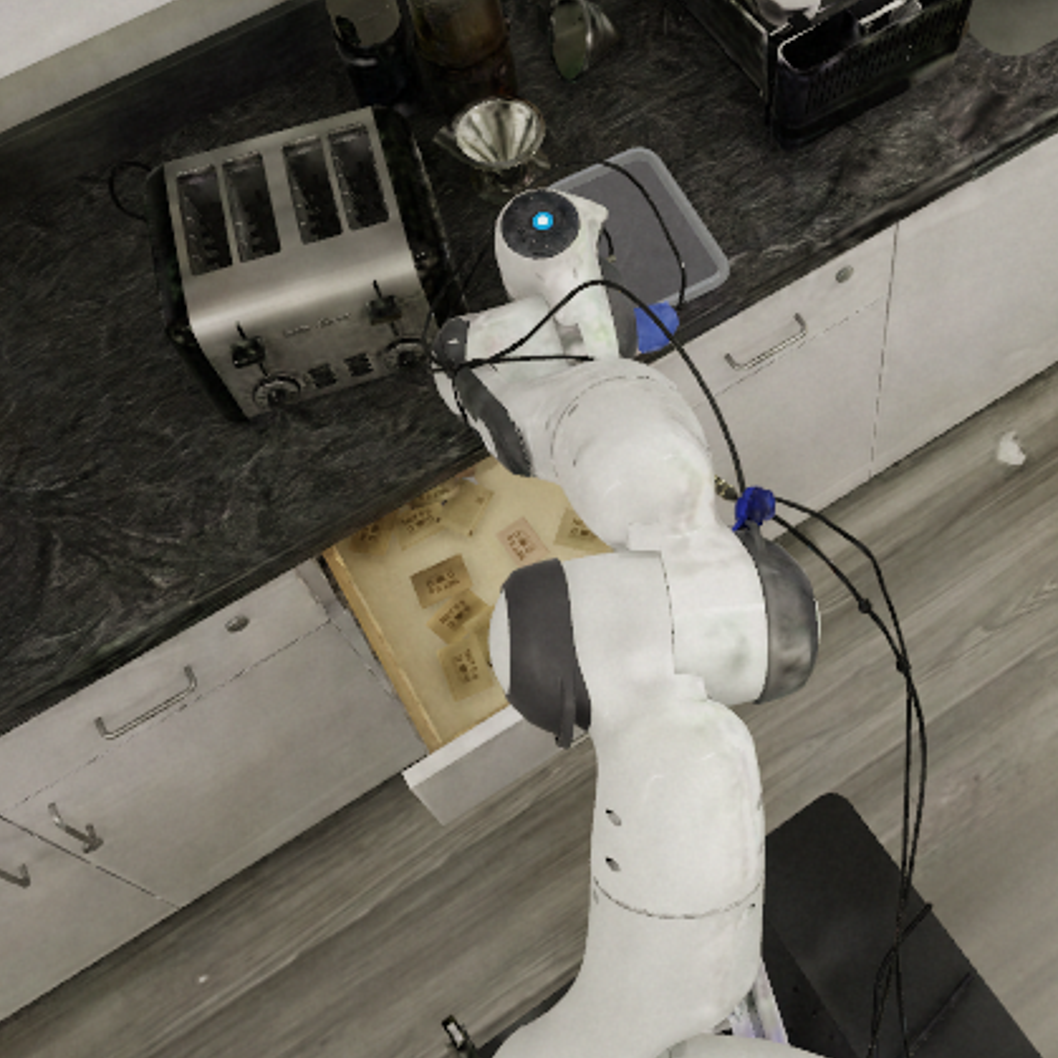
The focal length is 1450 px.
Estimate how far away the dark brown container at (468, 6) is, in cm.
169.7
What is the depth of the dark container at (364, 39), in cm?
169.5
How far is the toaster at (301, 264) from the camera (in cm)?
143.5
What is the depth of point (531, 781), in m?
2.226
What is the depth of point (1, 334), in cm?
164.9
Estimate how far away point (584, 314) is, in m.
1.254
